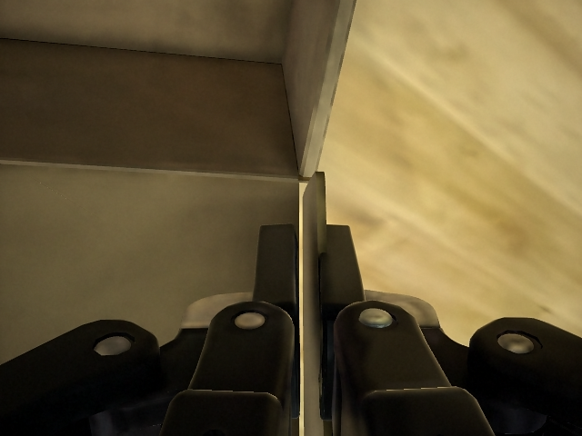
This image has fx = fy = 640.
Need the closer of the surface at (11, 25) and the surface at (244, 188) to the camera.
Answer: The surface at (244, 188) is the nearer one.
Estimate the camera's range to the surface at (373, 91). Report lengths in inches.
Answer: The camera is 10 in from the surface at (373, 91).
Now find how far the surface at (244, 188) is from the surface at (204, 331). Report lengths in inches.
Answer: I get 4 in.
